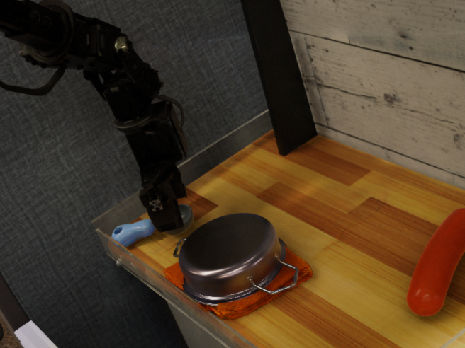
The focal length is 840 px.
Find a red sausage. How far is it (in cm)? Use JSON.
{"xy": [440, 267], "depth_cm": 62.7}
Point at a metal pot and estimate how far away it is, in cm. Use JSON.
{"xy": [220, 267], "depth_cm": 69.7}
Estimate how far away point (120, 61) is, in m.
0.713
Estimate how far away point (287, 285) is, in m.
0.706
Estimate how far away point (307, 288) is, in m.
0.700
